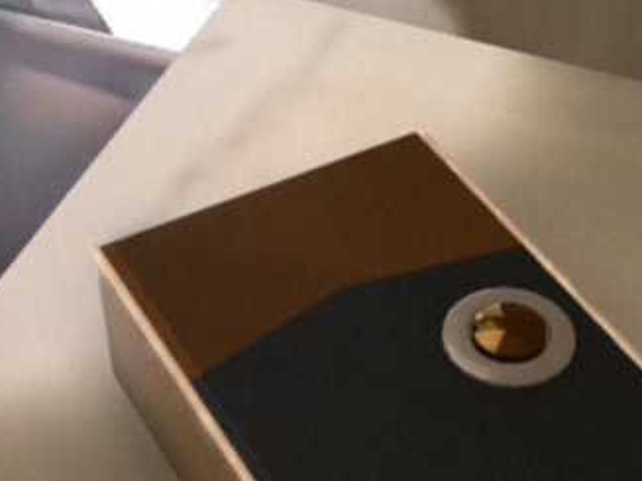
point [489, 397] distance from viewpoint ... 20 cm.
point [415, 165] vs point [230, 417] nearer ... Point [230, 417].
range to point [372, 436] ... 20 cm.
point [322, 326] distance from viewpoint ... 21 cm.
